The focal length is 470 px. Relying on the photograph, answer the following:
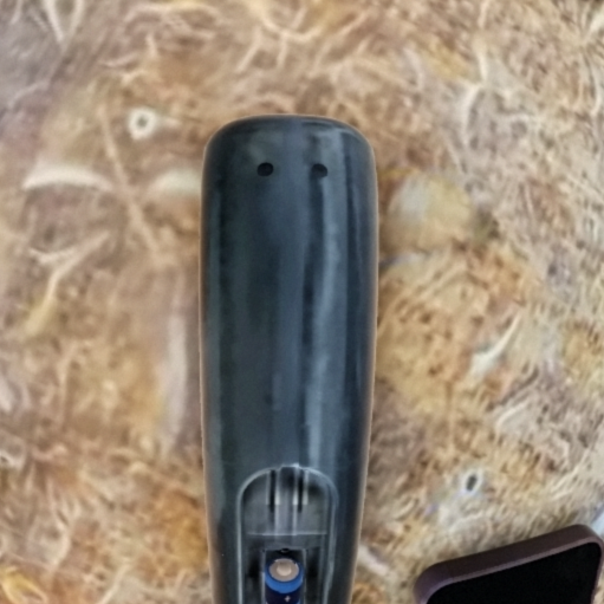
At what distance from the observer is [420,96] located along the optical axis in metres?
0.13

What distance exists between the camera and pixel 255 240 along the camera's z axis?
10.4 centimetres

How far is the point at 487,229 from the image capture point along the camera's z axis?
13.4 cm

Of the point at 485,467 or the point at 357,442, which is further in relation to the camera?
the point at 485,467

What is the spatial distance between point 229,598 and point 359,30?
17.1 cm

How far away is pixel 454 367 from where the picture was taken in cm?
13.5

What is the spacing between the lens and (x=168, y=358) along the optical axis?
0.422ft

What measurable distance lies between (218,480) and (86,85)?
0.12 metres

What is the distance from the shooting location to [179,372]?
0.13 metres

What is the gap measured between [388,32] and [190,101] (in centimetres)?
6.3

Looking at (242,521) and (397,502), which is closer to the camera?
(242,521)

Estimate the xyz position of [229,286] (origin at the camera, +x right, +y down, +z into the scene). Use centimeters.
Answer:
(-1.6, -0.4, 10.5)

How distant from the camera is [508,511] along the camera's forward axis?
14.1cm

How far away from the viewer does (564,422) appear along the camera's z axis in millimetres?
140

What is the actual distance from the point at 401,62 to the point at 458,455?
123mm

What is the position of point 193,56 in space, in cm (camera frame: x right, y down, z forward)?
(-3.0, -7.4, 12.4)

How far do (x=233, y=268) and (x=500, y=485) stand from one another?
11.3 centimetres

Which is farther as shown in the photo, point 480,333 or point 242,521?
point 480,333

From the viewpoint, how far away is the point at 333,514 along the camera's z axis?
0.11 meters

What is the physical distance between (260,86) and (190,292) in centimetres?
6.3

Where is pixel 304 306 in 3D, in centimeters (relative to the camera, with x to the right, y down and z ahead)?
(0.1, 0.1, 10.4)
